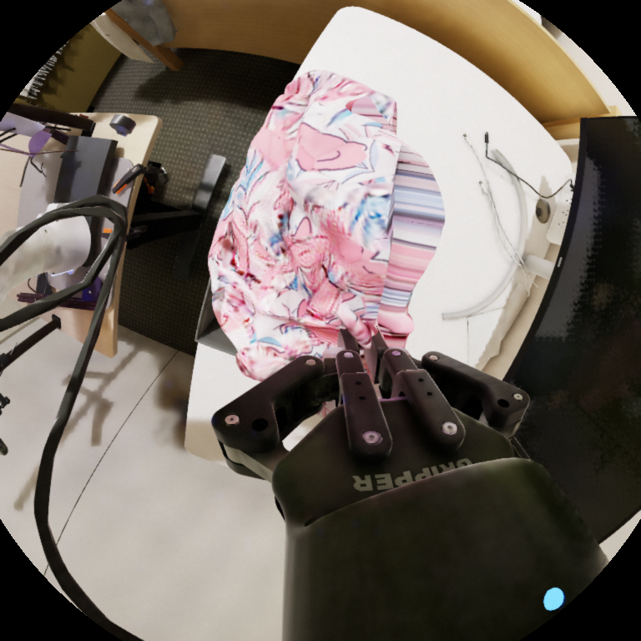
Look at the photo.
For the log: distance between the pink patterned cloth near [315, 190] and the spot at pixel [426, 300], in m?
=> 0.491 meters.
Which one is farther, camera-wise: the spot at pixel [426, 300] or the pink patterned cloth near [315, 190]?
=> The spot at pixel [426, 300].
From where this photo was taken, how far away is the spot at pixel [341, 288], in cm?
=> 14.1 centimeters.
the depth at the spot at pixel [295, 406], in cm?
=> 12.1 centimeters.
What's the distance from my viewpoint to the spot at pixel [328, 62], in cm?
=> 32.7 centimeters.
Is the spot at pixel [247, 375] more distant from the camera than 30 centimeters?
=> No.
